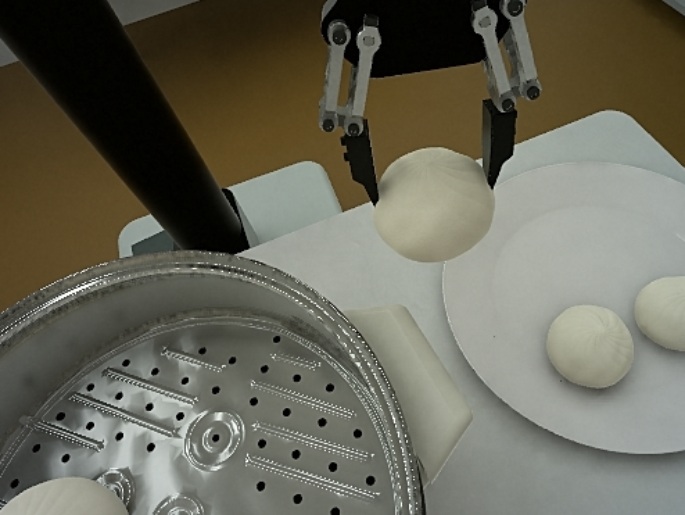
1. the surface at <128, 329> or the surface at <462, 338> nearer to camera
the surface at <128, 329>
2. the surface at <336, 507> or the surface at <341, 24> nearer to camera
the surface at <341, 24>
3. the surface at <232, 478> or the surface at <602, 79> nearer to camera
the surface at <232, 478>
4. Camera distance of the surface at <623, 329>, in cm?
40.6 cm
